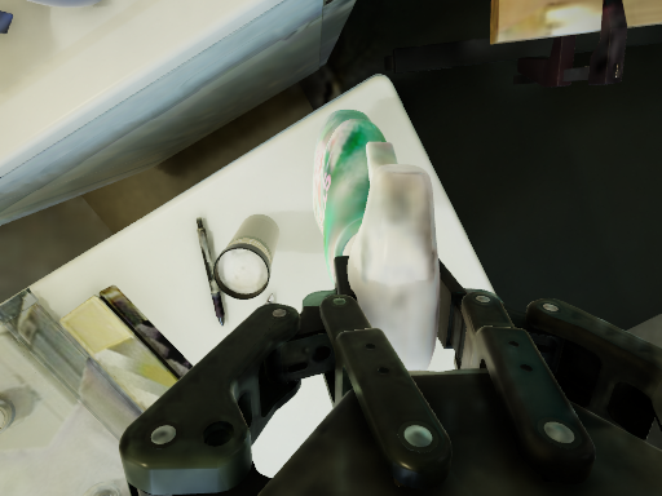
In the comparison between the pen near (208, 257) and the translucent jar near (260, 237), the closer to the camera is the translucent jar.
From the camera's viewpoint, the closer of the point at (392, 20) and the jar lid near (230, 269) is the jar lid near (230, 269).
The photo places the point at (277, 371) at a depth of 11.8 cm.
